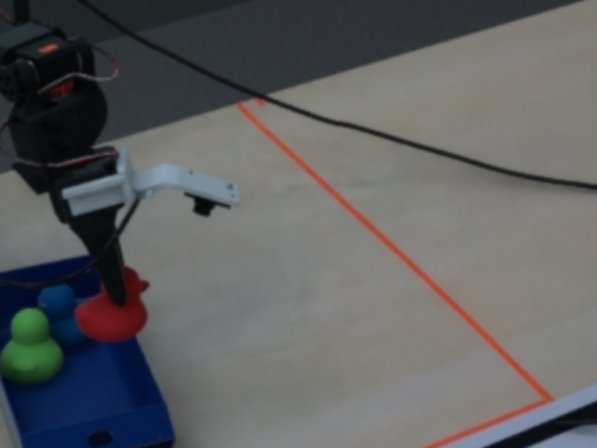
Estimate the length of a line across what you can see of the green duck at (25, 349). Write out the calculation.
Real span ≈ 4.9 cm
Edge pixels: (13, 320), (40, 383)
Apparent span = √((40 - 13)² + (383 - 320)²) = 69 px
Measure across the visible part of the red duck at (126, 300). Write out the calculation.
Real span ≈ 5.4 cm
Edge pixels: (91, 336), (147, 280)
Apparent span = √((147 - 91)² + (336 - 280)²) = 79 px
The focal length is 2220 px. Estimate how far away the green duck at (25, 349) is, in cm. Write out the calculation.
Distance from the camera = focal length × real span / apparent span = 2220 × 4.9 / 69 = 157.7 cm
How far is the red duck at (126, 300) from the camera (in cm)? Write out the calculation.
Distance from the camera = focal length × real span / apparent span = 2220 × 5.4 / 79 = 151.7 cm
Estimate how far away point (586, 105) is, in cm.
186.6
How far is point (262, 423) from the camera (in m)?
1.520
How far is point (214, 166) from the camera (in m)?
1.816
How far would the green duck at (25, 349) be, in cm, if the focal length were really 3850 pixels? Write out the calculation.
Distance from the camera = focal length × real span / apparent span = 3850 × 4.9 / 69 = 273.4 cm
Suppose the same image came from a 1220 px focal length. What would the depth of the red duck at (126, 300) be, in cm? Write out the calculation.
Distance from the camera = focal length × real span / apparent span = 1220 × 5.4 / 79 = 83.4 cm
